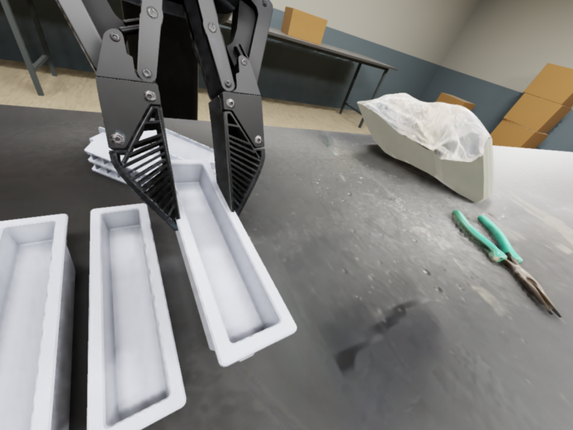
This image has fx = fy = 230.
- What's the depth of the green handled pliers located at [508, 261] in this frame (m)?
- 0.305 meters
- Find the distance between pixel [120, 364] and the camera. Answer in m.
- 0.114 meters
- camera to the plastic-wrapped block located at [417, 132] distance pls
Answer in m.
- 0.416 meters
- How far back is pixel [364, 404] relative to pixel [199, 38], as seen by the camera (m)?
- 0.022 meters
